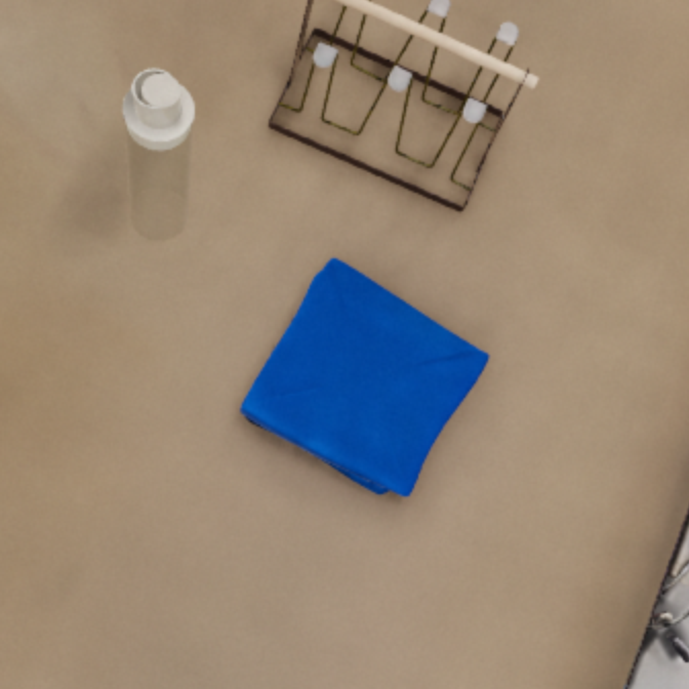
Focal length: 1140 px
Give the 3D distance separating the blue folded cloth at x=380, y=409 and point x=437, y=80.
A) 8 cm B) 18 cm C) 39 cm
C)
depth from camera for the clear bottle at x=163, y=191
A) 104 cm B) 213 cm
A)
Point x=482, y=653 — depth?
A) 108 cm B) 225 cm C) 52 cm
A)
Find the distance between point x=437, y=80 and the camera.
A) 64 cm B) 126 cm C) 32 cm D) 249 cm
B)
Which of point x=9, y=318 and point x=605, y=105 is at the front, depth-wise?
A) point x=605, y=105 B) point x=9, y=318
B)
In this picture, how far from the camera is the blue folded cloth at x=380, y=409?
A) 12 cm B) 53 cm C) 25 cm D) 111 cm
D)
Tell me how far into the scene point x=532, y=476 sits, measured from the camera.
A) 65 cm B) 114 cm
B)
